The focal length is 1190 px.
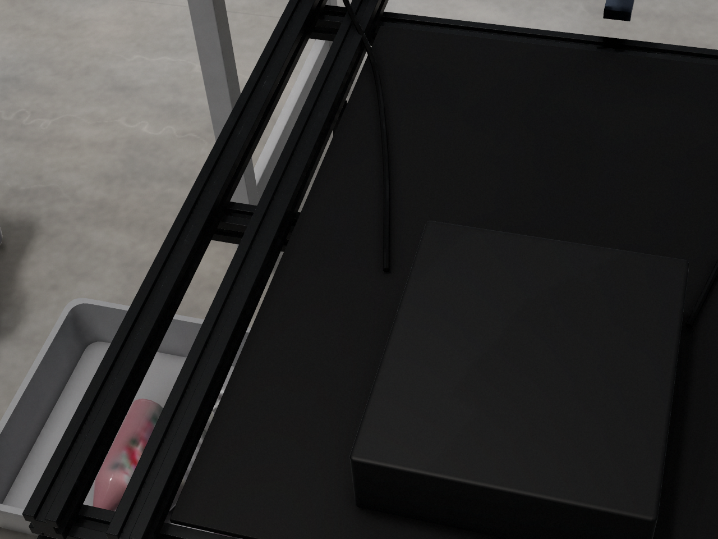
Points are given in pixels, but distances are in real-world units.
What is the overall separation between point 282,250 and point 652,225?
1.185 feet

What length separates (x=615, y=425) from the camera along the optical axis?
0.905 meters

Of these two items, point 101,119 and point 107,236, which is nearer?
point 107,236

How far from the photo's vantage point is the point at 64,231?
7.227ft

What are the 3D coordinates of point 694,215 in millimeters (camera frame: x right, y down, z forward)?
(322, -51, 1142)

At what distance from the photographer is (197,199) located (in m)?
1.167

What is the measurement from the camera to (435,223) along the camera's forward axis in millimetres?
1060

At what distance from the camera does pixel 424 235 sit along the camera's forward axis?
3.447 ft

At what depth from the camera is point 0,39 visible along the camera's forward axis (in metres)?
2.616

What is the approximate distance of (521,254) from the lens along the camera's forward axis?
3.373ft

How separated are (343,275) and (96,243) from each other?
115.8 cm

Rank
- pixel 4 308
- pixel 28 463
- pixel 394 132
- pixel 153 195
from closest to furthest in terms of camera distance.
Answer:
pixel 394 132, pixel 28 463, pixel 4 308, pixel 153 195

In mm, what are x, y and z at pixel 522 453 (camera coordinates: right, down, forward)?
(123, 138, 893)

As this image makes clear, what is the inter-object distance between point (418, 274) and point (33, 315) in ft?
4.001

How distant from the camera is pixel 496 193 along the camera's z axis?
1.178 m

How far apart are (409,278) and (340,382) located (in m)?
0.110

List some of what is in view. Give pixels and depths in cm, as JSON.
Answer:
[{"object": "black box", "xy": [582, 338], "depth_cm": 96.3}, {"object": "black cable", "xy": [352, 15], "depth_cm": 132.6}]

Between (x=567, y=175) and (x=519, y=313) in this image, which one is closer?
(x=519, y=313)
